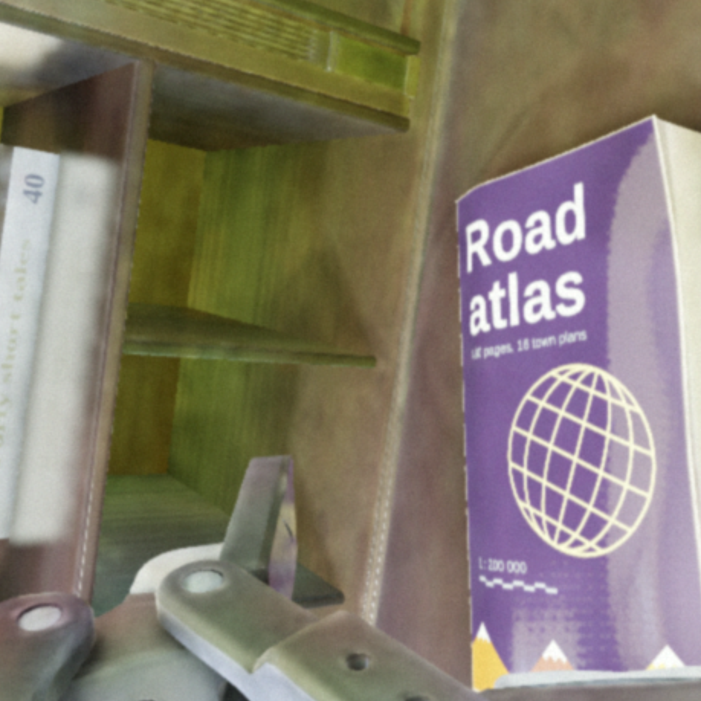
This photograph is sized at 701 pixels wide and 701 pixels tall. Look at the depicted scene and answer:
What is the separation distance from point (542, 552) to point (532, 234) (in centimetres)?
11.2

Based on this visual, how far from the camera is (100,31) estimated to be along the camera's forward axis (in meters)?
0.340

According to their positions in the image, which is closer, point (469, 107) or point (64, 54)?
point (64, 54)

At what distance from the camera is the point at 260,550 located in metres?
0.124

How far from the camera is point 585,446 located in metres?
0.281

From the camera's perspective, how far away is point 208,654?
0.336 ft

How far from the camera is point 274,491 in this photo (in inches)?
5.51

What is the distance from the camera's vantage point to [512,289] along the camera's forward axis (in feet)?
1.029

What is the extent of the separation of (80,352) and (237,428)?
180mm

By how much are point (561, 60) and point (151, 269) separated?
0.357 metres

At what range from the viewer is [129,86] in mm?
359

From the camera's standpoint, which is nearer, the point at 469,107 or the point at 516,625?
the point at 516,625

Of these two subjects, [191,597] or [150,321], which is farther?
[150,321]

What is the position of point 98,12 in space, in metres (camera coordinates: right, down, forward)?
(-0.095, -0.129, 0.339)

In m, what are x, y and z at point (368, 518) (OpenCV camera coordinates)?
(0.010, 0.082, 0.429)

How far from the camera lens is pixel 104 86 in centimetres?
38.5
